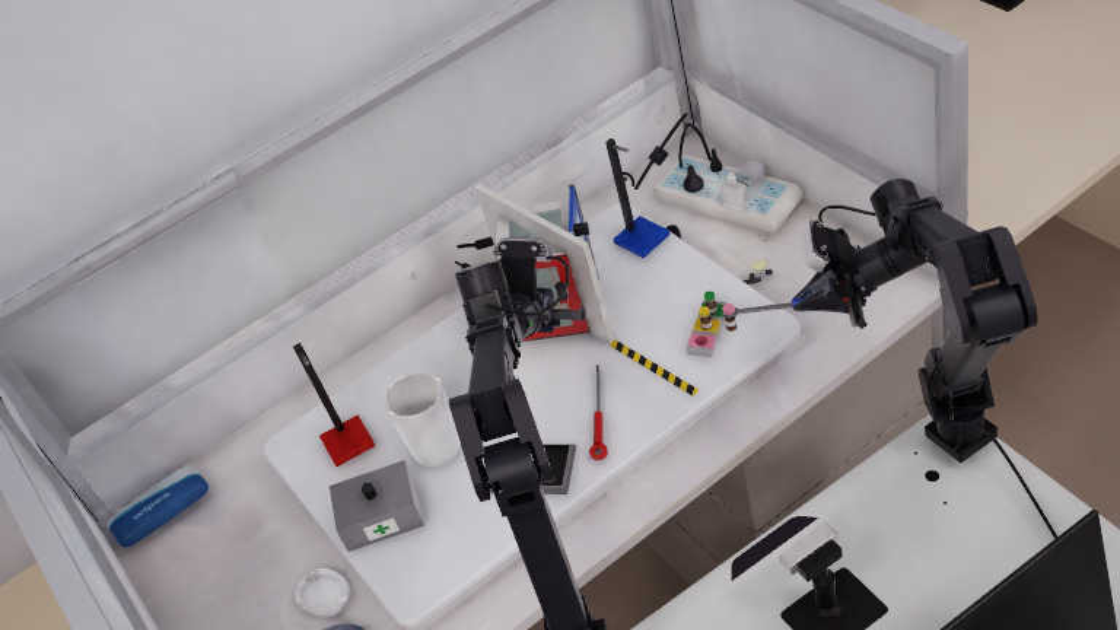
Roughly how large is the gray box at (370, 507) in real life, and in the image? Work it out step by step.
Physical span ≈ 11.9 cm
Endpoints: (334, 520), (416, 492)
Span in the image = sqrt((416 - 334)^2 + (520 - 492)^2) = 87 px
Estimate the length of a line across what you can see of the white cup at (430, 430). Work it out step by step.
Physical span ≈ 14.0 cm
Endpoints: (403, 376), (446, 462)
Span in the image = sqrt((446 - 403)^2 + (462 - 376)^2) = 96 px
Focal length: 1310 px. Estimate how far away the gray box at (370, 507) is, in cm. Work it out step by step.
Depth = focal length * physical span / span in the image = 1310 * 11.9 / 87 = 179.2 cm
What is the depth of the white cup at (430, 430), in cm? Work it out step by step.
Depth = focal length * physical span / span in the image = 1310 * 14.0 / 96 = 191.0 cm
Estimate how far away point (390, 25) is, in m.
2.033
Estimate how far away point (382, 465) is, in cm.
192.4
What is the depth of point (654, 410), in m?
1.886
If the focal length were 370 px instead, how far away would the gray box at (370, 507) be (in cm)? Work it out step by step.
Depth = focal length * physical span / span in the image = 370 * 11.9 / 87 = 50.6 cm
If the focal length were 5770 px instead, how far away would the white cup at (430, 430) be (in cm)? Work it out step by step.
Depth = focal length * physical span / span in the image = 5770 * 14.0 / 96 = 841.5 cm
